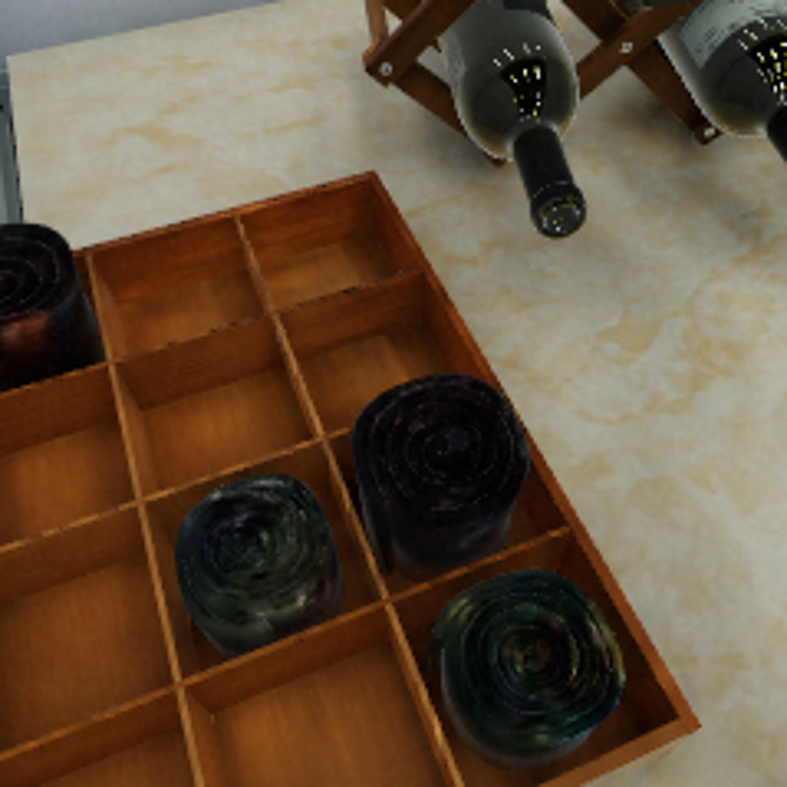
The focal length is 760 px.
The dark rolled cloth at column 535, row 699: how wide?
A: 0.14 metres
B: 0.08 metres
B
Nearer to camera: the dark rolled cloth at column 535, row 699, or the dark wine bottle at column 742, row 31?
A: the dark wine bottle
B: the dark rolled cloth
B
